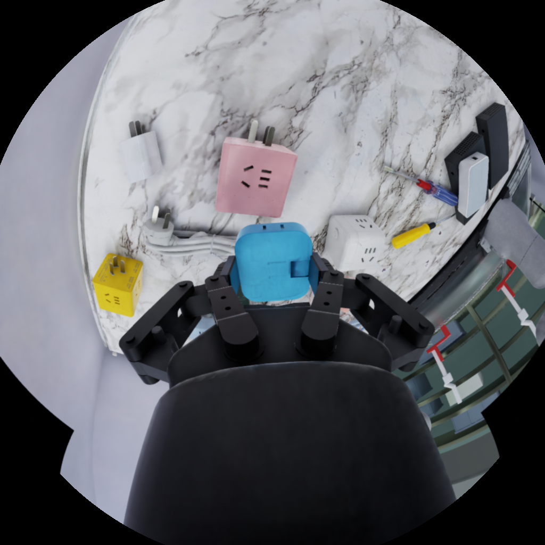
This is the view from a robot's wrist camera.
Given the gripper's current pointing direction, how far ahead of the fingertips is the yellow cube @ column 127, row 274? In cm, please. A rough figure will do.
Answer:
Roughly 6 cm.
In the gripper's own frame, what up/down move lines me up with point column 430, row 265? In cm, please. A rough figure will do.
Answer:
The TCP, moving up or down in the gripper's own frame to center on point column 430, row 265, needs to go 8 cm down.
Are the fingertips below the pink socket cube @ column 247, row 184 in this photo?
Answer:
Yes.
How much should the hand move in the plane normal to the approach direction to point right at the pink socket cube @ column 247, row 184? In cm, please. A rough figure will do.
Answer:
The sideways and vertical offset from the gripper's axis to the pink socket cube @ column 247, row 184 is 2 cm left and 6 cm up.
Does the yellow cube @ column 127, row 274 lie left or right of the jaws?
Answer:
Left.
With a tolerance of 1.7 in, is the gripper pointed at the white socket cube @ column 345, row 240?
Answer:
No
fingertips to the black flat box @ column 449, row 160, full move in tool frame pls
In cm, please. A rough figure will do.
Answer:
Shift 27 cm right, 13 cm up and 9 cm forward.
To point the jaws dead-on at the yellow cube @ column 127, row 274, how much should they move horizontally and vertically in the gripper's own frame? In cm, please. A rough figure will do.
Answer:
The alignment correction needed for the yellow cube @ column 127, row 274 in the end effector's frame is 19 cm left and 3 cm down.
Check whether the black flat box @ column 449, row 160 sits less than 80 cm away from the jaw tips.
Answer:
Yes
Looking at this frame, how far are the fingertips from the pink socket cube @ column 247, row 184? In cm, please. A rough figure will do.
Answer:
Distance is 7 cm.
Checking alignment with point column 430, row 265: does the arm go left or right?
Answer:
Should be right.
